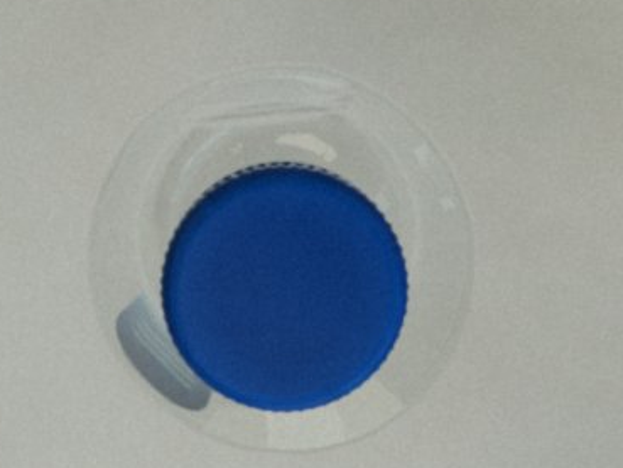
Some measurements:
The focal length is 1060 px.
> Does the spot at (x=115, y=142) or the spot at (x=247, y=375) sit farther from the camera?
the spot at (x=115, y=142)
> Can you tell how far the spot at (x=338, y=26) is from the camera? Don't use digits.
two hundred seventy-five millimetres
> Camera distance of the spot at (x=301, y=58)? Don't use digits.
two hundred seventy-five millimetres
